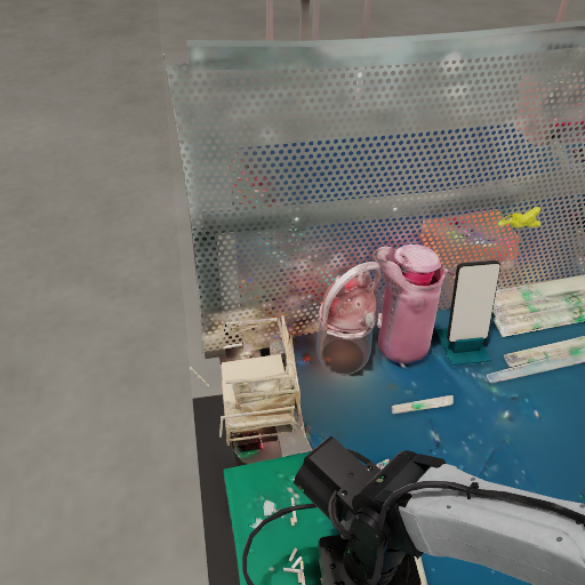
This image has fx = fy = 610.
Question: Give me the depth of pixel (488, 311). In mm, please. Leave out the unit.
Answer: 1019

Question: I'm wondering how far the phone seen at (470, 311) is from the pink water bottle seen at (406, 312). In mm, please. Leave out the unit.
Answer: 126

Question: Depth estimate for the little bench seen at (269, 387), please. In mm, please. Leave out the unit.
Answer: 900

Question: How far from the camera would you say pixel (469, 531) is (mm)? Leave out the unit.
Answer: 458

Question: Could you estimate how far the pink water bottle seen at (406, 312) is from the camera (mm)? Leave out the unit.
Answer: 962

